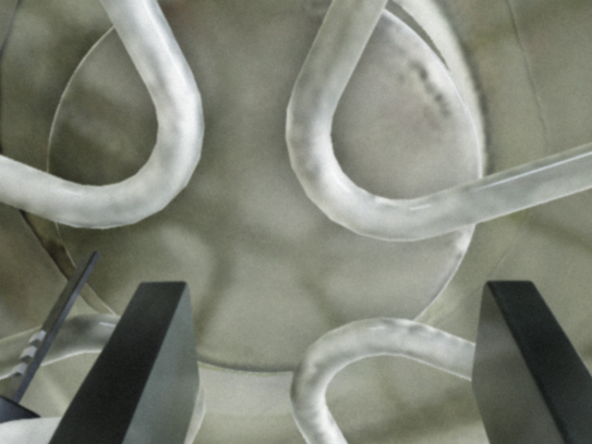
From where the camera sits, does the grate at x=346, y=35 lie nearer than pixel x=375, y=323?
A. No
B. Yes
B.
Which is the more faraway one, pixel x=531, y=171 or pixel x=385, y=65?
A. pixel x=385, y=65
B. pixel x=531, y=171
A.
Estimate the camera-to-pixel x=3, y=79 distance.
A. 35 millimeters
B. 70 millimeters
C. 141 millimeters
C.
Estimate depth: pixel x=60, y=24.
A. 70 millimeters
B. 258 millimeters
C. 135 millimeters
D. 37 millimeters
C.
